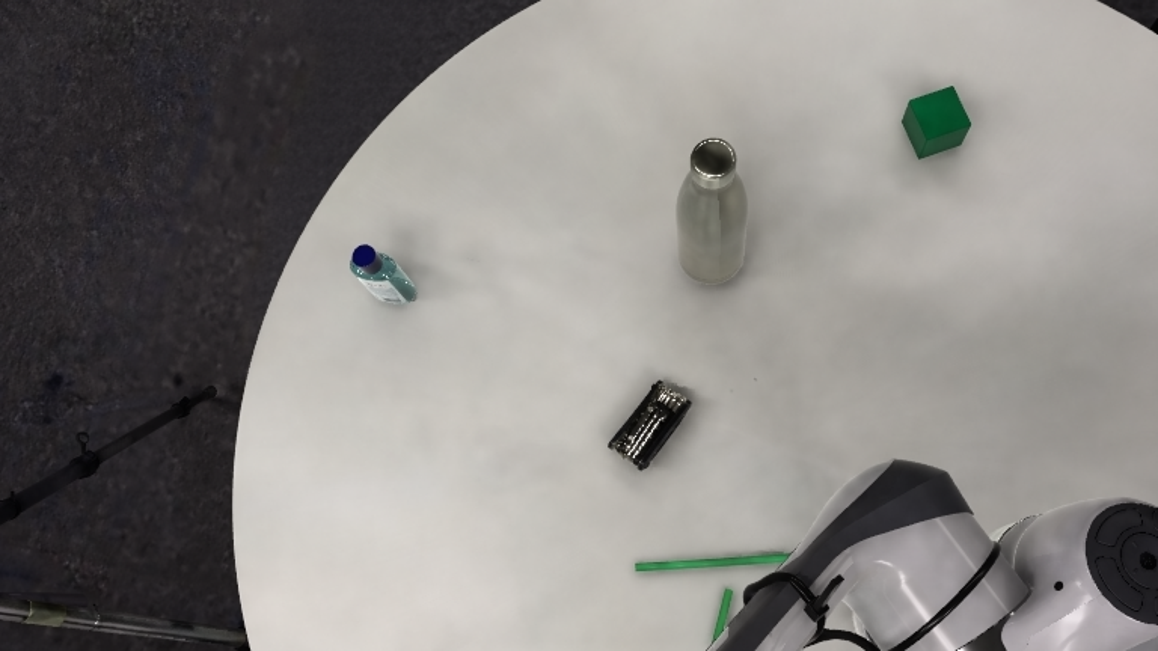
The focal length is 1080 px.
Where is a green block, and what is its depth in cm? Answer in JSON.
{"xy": [929, 125], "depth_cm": 112.6}
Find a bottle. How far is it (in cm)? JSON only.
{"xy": [701, 229], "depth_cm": 100.5}
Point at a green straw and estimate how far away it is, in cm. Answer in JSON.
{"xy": [688, 565], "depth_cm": 107.1}
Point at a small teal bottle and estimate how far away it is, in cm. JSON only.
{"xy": [386, 288], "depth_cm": 113.8}
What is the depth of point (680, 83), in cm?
122.8
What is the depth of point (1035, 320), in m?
1.107
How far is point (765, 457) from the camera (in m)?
1.100
